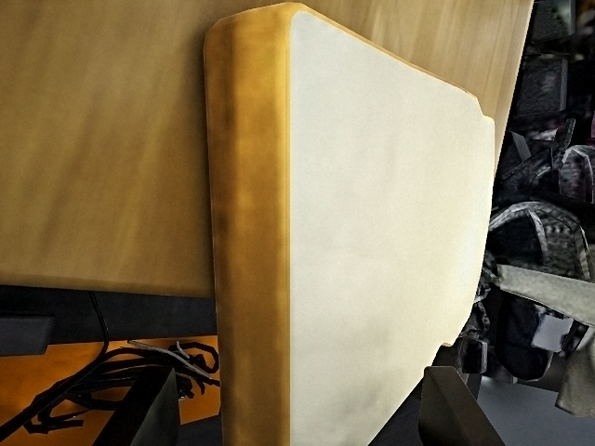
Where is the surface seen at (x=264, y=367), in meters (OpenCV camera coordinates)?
(-0.006, 0.028, 0.069)

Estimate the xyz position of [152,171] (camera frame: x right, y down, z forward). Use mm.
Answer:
(-26, -9, 63)

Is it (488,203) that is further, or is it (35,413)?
(35,413)

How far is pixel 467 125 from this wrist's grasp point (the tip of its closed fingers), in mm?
100

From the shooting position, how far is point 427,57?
138 mm

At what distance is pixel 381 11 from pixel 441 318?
107 millimetres

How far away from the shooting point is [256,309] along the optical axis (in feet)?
0.220

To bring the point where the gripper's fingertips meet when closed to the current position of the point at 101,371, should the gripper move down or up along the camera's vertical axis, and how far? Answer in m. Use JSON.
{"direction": "down", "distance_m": 0.267}

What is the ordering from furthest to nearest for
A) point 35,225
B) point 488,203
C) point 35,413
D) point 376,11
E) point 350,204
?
1. point 35,413
2. point 488,203
3. point 376,11
4. point 350,204
5. point 35,225

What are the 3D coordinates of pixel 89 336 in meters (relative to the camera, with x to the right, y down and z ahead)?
(-0.454, 0.249, 0.767)

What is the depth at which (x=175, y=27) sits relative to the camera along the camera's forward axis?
0.062 m

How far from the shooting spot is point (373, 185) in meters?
0.079

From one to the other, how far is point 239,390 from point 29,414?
474 millimetres

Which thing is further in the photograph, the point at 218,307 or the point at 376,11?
the point at 376,11

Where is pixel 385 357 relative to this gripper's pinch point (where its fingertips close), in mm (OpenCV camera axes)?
(24, -9, 1)

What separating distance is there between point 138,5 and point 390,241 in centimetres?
7.1

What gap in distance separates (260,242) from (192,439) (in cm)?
118.4

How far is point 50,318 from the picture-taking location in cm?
64.2

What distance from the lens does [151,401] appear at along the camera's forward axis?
76 mm

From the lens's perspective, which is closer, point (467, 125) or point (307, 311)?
point (307, 311)

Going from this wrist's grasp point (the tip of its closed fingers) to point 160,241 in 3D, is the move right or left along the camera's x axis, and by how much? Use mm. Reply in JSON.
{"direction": "left", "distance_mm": 26}

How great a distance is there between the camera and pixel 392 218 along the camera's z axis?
0.291ft

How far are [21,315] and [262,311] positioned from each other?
735 millimetres

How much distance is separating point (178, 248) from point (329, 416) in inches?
1.99

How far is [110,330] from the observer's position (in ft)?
2.619

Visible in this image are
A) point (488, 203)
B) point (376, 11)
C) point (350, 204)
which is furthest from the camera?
point (488, 203)

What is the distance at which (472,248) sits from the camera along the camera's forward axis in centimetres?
14.8
